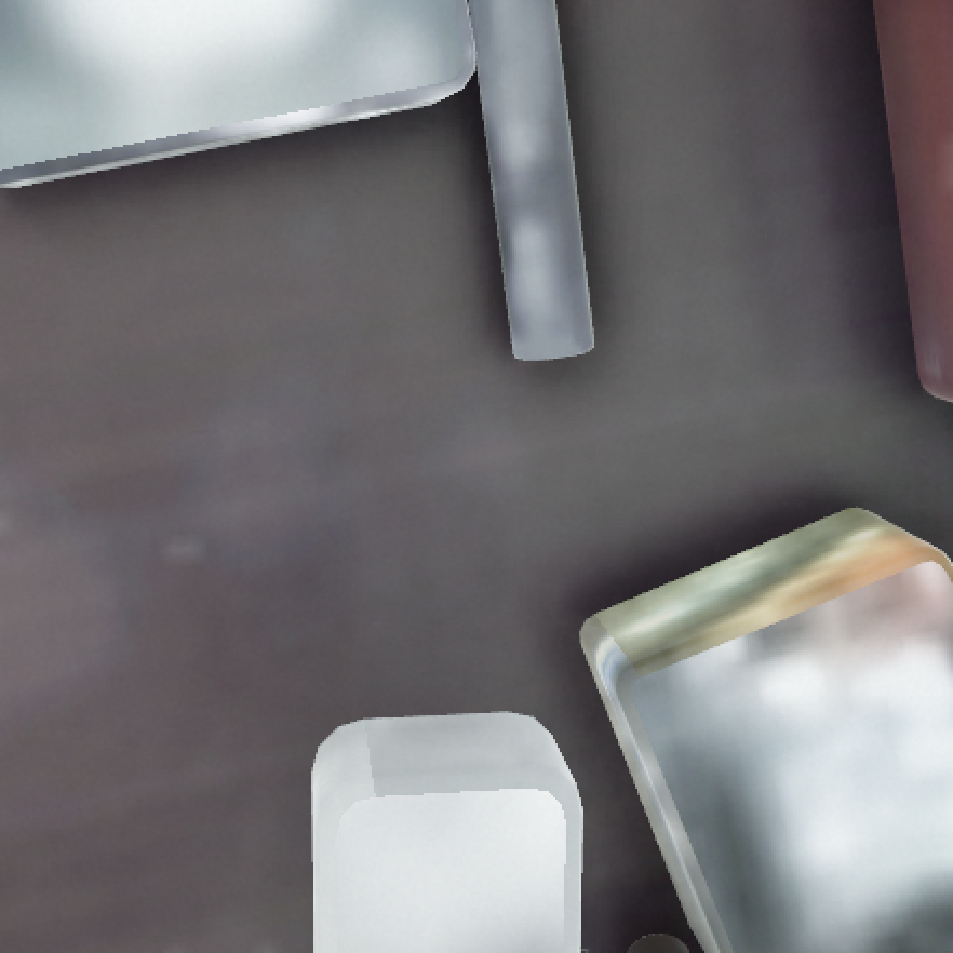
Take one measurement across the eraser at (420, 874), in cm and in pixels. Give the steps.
Real size ~ 1.9 cm
Edges: (313, 874), (580, 874)
Size in pixels = 580 - 313 = 267 px
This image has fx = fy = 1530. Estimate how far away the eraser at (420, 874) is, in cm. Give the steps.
Distance from the camera = focal length * real size / size in pixels = 1530 * 1.9 / 267 = 10.9 cm
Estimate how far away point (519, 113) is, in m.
0.17
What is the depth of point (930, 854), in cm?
17.8
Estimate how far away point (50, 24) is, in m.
0.16
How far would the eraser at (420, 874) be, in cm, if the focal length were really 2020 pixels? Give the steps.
Distance from the camera = focal length * real size / size in pixels = 2020 * 1.9 / 267 = 14.4 cm
